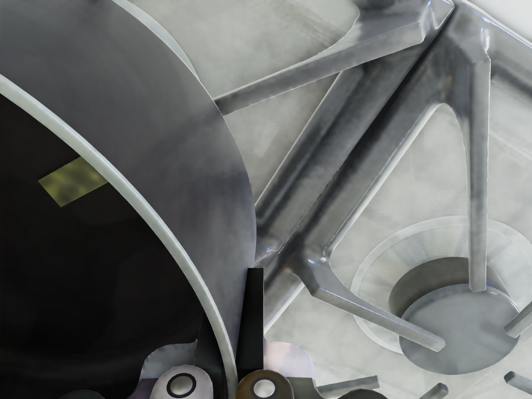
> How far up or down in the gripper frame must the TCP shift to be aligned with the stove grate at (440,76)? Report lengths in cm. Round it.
up: 5 cm
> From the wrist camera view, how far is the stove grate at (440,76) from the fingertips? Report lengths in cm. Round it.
roughly 12 cm
